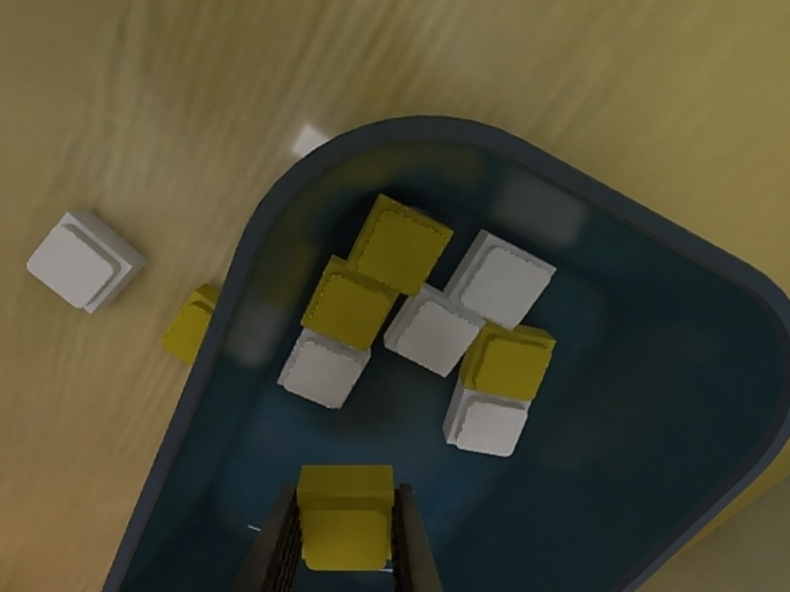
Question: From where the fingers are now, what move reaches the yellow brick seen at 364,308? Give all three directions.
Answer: 0.2 inches to the right, 2.8 inches up, 0.6 inches forward

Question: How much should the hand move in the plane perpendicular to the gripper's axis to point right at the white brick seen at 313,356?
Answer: 0.6 inches to the left, 2.0 inches up

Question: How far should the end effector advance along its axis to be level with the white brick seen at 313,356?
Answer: roughly 0.8 inches

